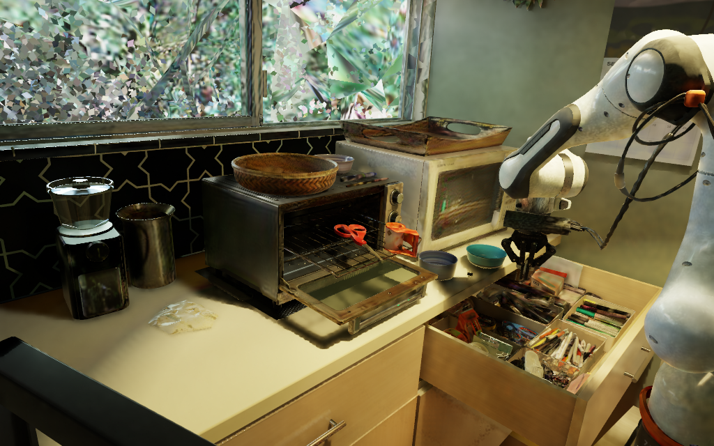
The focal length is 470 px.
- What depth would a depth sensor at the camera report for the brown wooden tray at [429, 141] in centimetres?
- around 131cm
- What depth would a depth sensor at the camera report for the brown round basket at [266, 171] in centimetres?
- around 120cm
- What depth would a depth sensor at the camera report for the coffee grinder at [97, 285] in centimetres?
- around 98cm
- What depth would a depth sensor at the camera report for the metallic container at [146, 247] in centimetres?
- around 110cm
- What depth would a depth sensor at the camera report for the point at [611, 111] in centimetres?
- around 78cm
